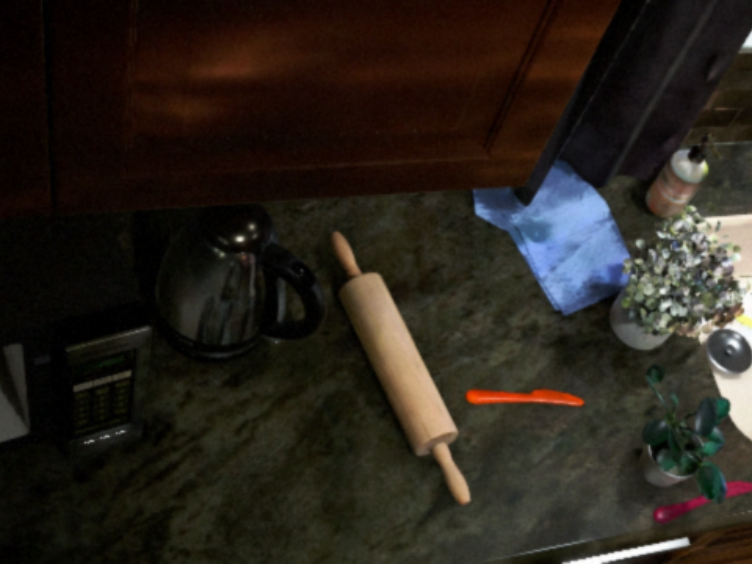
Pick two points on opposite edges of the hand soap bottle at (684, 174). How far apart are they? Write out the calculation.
Actual size ≈ 6.2 cm
Edge pixels: (667, 162), (700, 186)
Size in pixels = √((700 − 667)² + (186 − 162)²) = 41 px
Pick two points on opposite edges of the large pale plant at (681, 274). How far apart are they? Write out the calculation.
Actual size ≈ 17.4 cm
Edge pixels: (622, 290), (740, 259)
Size in pixels = √((740 − 622)² + (290 − 259)²) = 122 px
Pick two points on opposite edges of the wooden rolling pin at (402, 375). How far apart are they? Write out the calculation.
Actual size ≈ 42.4 cm
Edge pixels: (332, 233), (467, 504)
Size in pixels = √((467 − 332)² + (504 − 233)²) = 303 px
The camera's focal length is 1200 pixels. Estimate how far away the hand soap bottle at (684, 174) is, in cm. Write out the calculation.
Distance = focal length × actual size / size in pixels = 1200 × 6.2 / 41 = 181.5 cm
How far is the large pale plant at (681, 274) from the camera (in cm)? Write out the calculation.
Distance = focal length × actual size / size in pixels = 1200 × 17.4 / 122 = 171.1 cm
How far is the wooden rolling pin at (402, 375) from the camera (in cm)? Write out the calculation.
Distance = focal length × actual size / size in pixels = 1200 × 42.4 / 303 = 167.9 cm
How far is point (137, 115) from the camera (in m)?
0.960
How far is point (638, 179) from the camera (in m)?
1.945
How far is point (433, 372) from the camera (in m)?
1.657
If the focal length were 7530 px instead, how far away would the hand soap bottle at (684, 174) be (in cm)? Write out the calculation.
Distance = focal length × actual size / size in pixels = 7530 × 6.2 / 41 = 1138.7 cm
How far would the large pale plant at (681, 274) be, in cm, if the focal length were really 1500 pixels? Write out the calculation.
Distance = focal length × actual size / size in pixels = 1500 × 17.4 / 122 = 213.9 cm
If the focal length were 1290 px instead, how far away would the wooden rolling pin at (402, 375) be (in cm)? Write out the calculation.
Distance = focal length × actual size / size in pixels = 1290 × 42.4 / 303 = 180.5 cm
